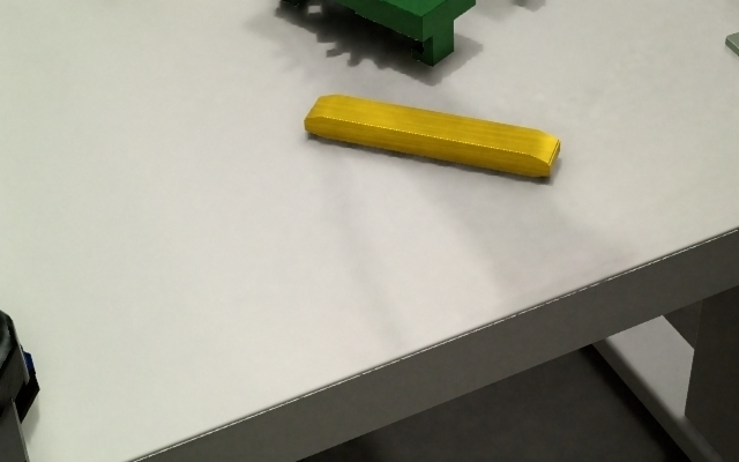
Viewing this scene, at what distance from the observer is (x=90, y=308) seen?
0.378m

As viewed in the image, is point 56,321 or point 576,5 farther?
point 576,5

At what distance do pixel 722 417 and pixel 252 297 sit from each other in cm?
89.3

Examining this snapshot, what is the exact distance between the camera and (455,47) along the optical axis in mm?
466

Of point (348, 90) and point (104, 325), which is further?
point (348, 90)

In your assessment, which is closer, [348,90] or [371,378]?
[371,378]

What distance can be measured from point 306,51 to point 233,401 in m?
0.160

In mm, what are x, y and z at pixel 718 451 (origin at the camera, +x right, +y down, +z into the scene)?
(313, 197, 1216)

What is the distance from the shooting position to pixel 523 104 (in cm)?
44.0

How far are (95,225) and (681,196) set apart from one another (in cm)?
17.5

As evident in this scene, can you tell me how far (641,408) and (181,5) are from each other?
0.910m

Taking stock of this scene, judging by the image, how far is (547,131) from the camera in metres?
0.429

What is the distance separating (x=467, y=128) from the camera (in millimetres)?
417

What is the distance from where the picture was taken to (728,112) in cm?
43.2

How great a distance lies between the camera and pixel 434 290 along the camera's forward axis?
0.377 meters

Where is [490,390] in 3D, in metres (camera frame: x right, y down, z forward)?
(0.118, 0.157, 1.331)

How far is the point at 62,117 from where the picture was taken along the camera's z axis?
0.447 m
